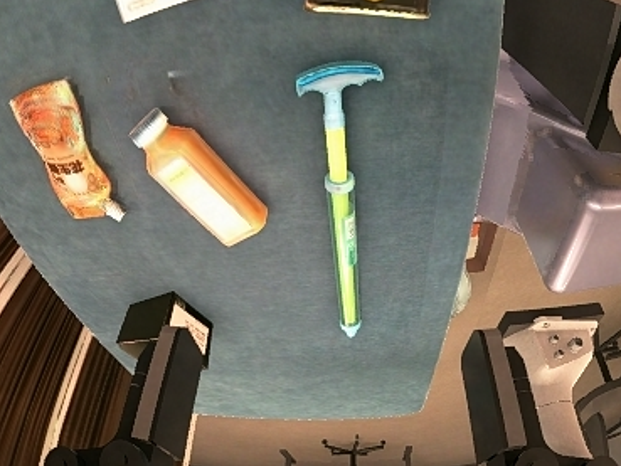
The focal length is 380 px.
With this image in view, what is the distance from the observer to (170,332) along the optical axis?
10.6cm

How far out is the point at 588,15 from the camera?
0.926ft

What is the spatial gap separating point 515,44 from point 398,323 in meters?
0.474

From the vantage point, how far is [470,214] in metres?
0.425

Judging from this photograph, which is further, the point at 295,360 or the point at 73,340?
the point at 73,340

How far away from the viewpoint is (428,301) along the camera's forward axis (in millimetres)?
548

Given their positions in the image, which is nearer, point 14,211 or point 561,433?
point 561,433

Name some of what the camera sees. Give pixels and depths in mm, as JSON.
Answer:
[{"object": "orange bottle", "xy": [222, 206], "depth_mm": 383}, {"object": "orange spout pouch", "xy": [58, 150], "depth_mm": 366}]

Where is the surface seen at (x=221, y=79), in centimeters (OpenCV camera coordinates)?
(-8.5, -14.0, 33.1)

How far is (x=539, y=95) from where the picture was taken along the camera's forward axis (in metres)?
0.513

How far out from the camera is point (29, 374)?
0.827 metres

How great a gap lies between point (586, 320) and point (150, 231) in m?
0.713

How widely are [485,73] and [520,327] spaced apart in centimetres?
43.2

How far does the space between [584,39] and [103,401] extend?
1.511 metres

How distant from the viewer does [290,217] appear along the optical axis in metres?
0.445

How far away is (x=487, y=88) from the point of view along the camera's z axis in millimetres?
316

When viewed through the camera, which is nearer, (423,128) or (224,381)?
(423,128)

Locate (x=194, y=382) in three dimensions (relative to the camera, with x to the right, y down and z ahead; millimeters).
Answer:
(-37, 48, 113)
